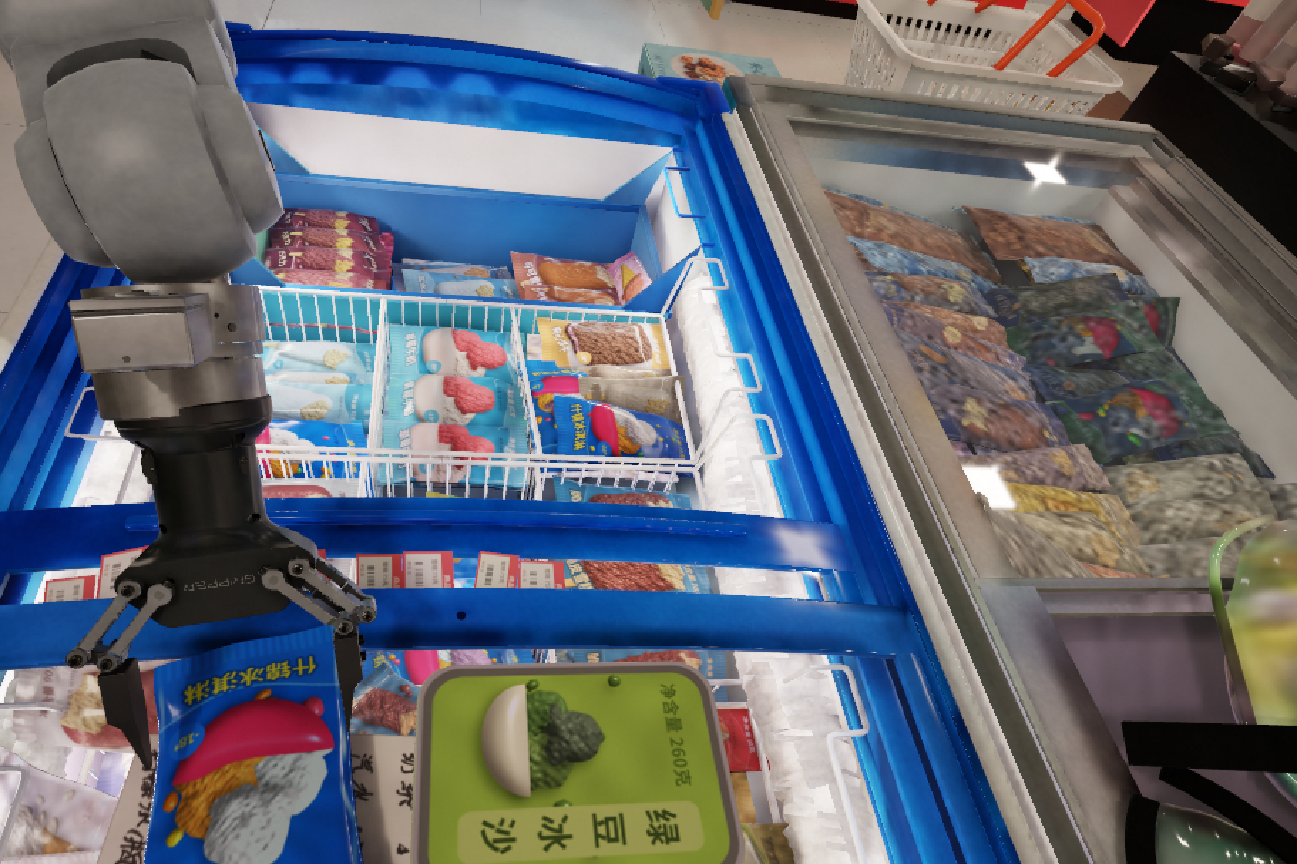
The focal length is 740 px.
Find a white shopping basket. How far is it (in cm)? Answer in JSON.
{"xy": [917, 6], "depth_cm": 139.5}
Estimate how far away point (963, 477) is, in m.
0.709
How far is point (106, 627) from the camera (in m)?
0.355
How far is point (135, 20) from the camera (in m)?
0.336
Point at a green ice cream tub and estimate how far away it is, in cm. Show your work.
Location: (544, 750)
Opposite edges: (412, 789), (731, 779)
Apparent size = sqrt((731 - 412)^2 + (789 - 779)^2) = 319 px
Real size ≈ 18.3 cm
Depth = focal length * real size / apparent size = 740 * 18.3 / 319 = 42.5 cm
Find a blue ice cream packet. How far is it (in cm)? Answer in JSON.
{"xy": [281, 854], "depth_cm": 39.2}
